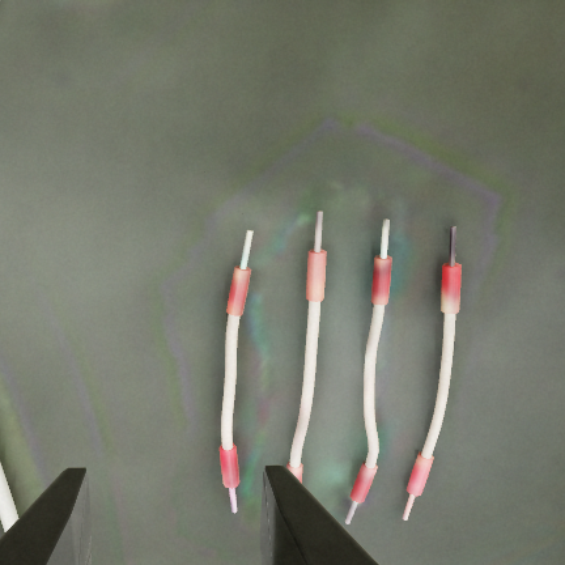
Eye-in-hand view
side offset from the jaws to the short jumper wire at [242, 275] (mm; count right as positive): +14
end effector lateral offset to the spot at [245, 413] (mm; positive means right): +16
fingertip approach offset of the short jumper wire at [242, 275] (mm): 60
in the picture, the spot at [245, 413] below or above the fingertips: above
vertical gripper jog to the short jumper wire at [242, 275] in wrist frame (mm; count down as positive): -6
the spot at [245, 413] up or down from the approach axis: down
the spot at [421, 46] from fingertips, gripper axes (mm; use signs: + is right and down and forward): [+48, -52, +66]
